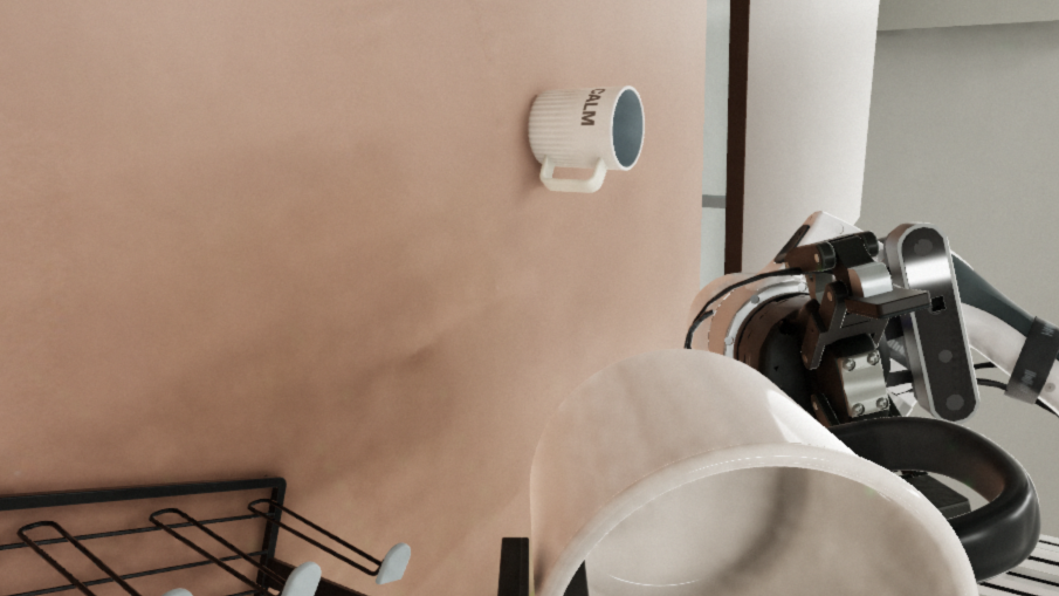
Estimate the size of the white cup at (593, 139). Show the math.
Physical size ≈ 11.7 cm
Edges: (530, 143), (643, 137)
Size in pixels = √((643 − 530)² + (143 − 137)²) = 113 px
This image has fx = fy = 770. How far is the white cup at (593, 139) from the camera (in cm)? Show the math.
Distance from the camera = focal length × physical size ÷ size in pixels = 770 × 11.7 ÷ 113 = 79.7 cm
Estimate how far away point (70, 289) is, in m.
0.405
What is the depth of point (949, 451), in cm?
20.7
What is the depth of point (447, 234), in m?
0.679
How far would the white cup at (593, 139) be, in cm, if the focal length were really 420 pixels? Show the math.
Distance from the camera = focal length × physical size ÷ size in pixels = 420 × 11.7 ÷ 113 = 43.5 cm
